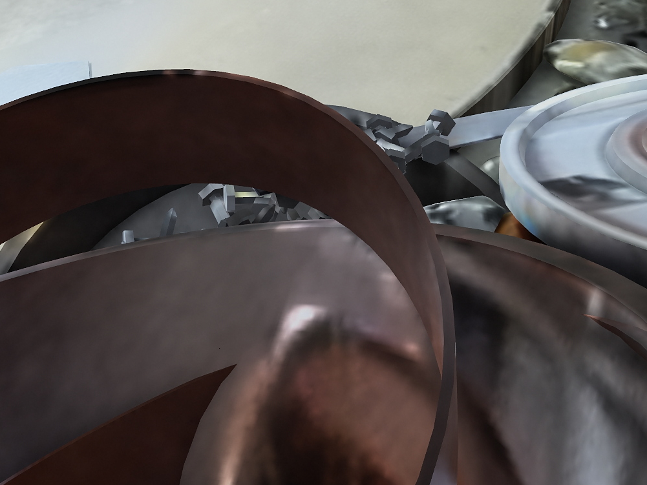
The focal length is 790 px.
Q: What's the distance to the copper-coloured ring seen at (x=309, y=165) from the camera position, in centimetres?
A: 11.2
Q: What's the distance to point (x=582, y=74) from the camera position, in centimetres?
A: 23.0
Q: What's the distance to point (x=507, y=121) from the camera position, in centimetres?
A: 17.8
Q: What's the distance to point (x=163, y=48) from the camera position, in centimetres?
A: 24.9
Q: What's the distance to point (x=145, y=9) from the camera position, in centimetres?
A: 26.5
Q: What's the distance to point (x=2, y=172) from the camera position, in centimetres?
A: 11.8
